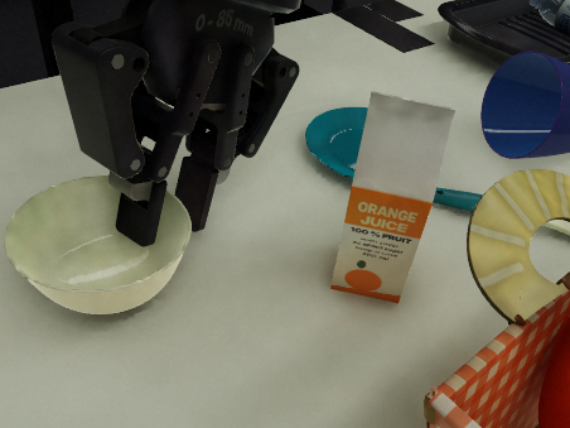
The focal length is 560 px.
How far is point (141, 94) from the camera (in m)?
0.258
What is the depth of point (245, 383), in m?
0.260
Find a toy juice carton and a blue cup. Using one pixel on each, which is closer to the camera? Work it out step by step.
Toy juice carton: pixel (376, 251), depth ≈ 28.6 cm
Blue cup: pixel (537, 116), depth ≈ 46.7 cm
Compare the depths: 28.6 < 46.7
Closer to the camera: toy juice carton
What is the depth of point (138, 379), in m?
0.254
